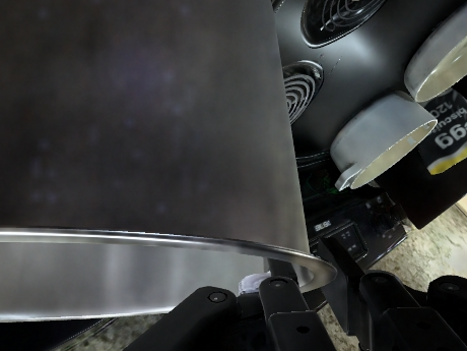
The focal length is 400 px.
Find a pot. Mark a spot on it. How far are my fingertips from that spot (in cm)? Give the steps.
Where the fingertips would meet: at (299, 260), depth ≈ 16.7 cm
Pot: at (392, 116), depth ≈ 84.5 cm
Ahead = object depth - fingertip depth = 84.5 - 16.7 = 67.8 cm
Right of the fingertips ≈ 32.0 cm
Down from the fingertips ≈ -14.8 cm
Distance = √(ahead² + right² + down²) = √(67.8² + 32.0² + (-14.8)²) = 76.4 cm
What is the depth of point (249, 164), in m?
0.10
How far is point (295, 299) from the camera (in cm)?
11.1
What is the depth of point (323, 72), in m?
0.64
